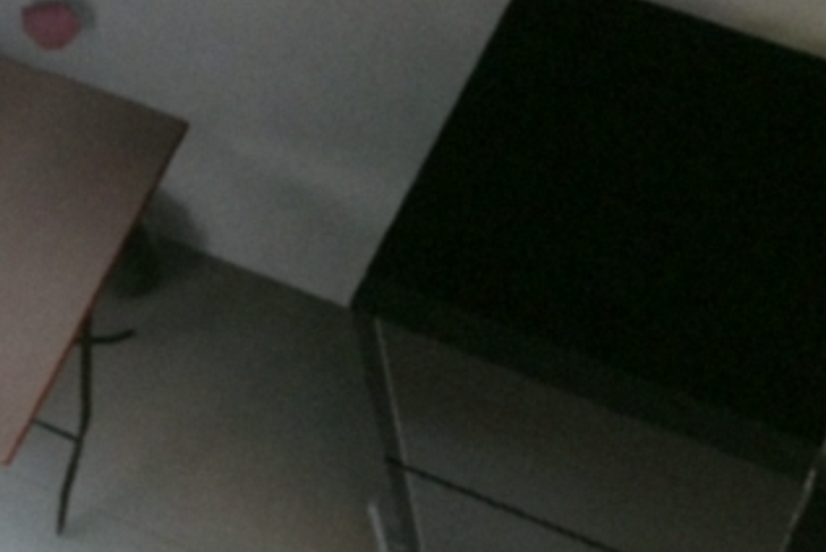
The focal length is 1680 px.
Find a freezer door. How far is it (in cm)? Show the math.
Pixel: (432, 417)
Opposite edges: (361, 361), (791, 527)
Apparent size = sqrt((791 - 361)^2 + (527 - 361)^2) = 461 px
Real size ≈ 65.3 cm
Depth = focal length * real size / apparent size = 1680 * 65.3 / 461 = 238.0 cm
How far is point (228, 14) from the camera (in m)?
3.151
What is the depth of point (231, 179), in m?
3.766
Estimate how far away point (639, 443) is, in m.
2.254
